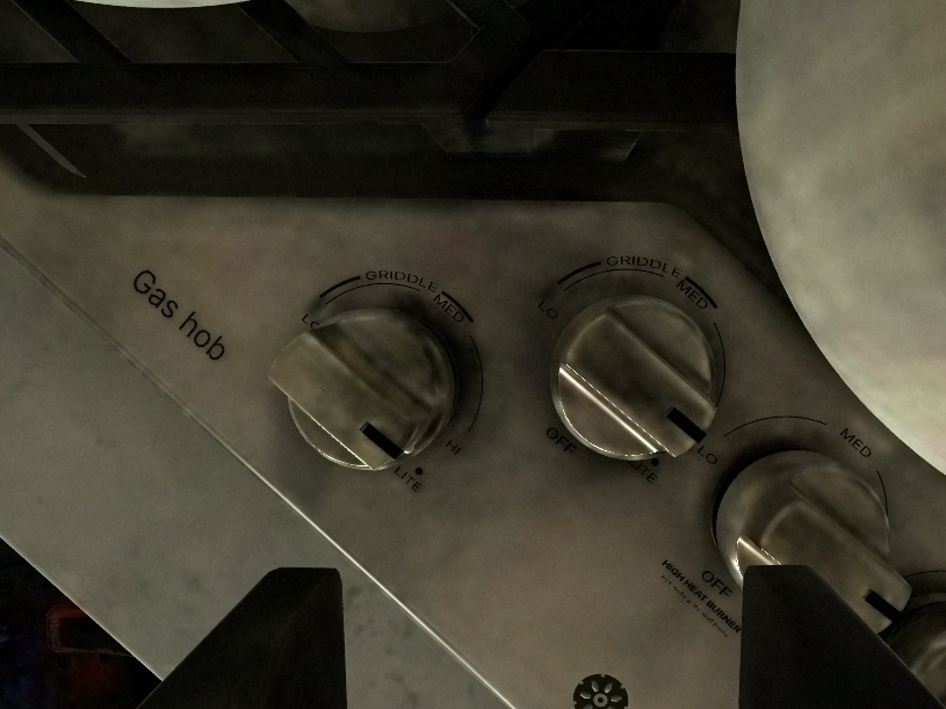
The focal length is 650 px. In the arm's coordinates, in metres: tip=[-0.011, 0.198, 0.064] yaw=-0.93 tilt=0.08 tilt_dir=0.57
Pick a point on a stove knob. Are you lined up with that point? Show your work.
Stove knob: at (644, 351)
Spot straight below the gripper: (551, 453)
Offset right in the image ≈ 0.021 m
Offset up in the image ≈ 0.032 m
Image right, in the arm's axes = (cos(yaw), sin(yaw)) = (cos(-0.93), sin(-0.93)) = (0.598, -0.802)
Image up, in the arm's axes = (-sin(yaw), cos(yaw)) = (0.802, 0.598)
Move = offset right × image right + offset up × image up = 0.021 × (0.598, -0.802) + 0.032 × (0.802, 0.598) = (0.038, 0.002) m
New position = tip + move = (-0.011, 0.198) + (0.038, 0.002) = (0.027, 0.200) m
Length of the move = √(0.038² + 0.002²) = 0.038 m
Lined up (within 0.02 m)? 0.038 ≥ 0.02, so no
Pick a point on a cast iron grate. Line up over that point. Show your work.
Cast iron grate: at (593, 88)
Spot straight below the gripper: (551, 453)
Offset right in the image ≈ 0.010 m
Offset up in the image ≈ 0.092 m
Image right, in the arm's axes = (cos(yaw), sin(yaw)) = (cos(-0.93), sin(-0.93)) = (0.598, -0.802)
Image up, in the arm's axes = (-sin(yaw), cos(yaw)) = (0.802, 0.598)
Move = offset right × image right + offset up × image up = 0.010 × (0.598, -0.802) + 0.092 × (0.802, 0.598) = (0.080, 0.047) m
New position = tip + move = (-0.011, 0.198) + (0.080, 0.047) = (0.069, 0.245) m
Length of the move = √(0.080² + 0.047²) = 0.093 m
Lined up before moving (within 0.02 m)? 0.093 ≥ 0.02, so no
